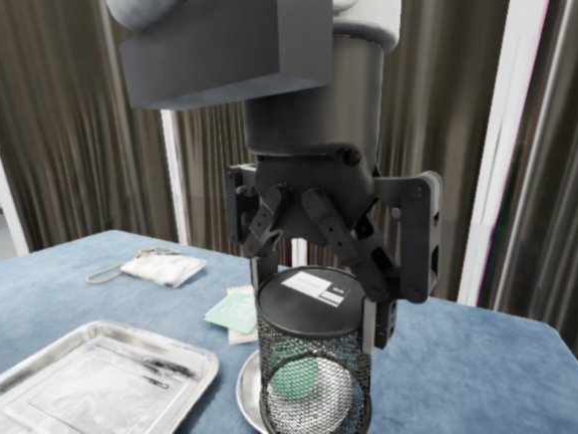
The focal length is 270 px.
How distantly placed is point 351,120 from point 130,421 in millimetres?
377

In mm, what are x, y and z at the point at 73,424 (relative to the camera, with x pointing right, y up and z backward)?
(-235, -226, -289)

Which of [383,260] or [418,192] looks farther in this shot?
[383,260]

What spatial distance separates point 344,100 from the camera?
0.382 feet

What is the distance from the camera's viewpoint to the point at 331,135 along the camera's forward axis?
119 mm

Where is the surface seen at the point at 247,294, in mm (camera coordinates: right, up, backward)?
(-78, -144, -496)

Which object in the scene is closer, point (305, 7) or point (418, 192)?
point (305, 7)

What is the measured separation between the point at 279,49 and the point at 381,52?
86mm

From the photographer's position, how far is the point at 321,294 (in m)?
0.19

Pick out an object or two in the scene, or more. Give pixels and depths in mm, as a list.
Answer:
- white snack bag (150, 266): 595 mm
- notebook (253, 336): 403 mm
- green packet (243, 309): 446 mm
- mesh holder (297, 299): 182 mm

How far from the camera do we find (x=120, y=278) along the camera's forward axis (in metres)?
0.59

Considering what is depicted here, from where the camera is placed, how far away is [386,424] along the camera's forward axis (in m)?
0.29

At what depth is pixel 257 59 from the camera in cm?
6.9

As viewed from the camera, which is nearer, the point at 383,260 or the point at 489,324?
the point at 383,260

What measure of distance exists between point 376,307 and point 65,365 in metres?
0.45

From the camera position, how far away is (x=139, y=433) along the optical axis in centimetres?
27.9

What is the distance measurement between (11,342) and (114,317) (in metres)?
0.14

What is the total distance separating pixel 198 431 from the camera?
28.2 cm
